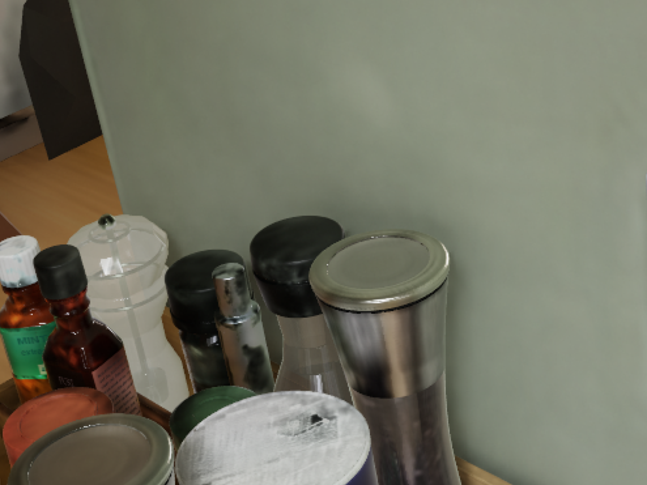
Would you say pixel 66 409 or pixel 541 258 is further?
pixel 66 409

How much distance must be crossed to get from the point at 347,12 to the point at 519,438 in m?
0.228

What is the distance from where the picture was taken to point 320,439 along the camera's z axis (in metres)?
0.636

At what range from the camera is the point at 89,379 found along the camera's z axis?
82.2 cm

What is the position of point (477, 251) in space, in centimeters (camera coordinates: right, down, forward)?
(7.3, 0.4, 69.0)

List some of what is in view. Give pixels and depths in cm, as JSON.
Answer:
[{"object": "dark sauce bottle", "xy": [77, 351], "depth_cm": 81.9}]

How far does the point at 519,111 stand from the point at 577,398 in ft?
0.474

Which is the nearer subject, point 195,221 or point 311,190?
point 311,190

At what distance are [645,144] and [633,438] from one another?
6.07 inches

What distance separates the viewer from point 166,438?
56.6 cm

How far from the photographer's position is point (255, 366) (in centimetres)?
77.8

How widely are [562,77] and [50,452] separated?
0.255 meters

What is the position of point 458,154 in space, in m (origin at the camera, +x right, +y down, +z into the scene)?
(0.062, -0.040, 0.670)

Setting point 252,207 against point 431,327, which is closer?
point 431,327

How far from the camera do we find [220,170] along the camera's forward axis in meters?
0.838

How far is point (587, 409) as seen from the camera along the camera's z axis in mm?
679

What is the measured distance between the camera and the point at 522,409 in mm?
718

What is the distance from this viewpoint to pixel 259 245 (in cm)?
72.3
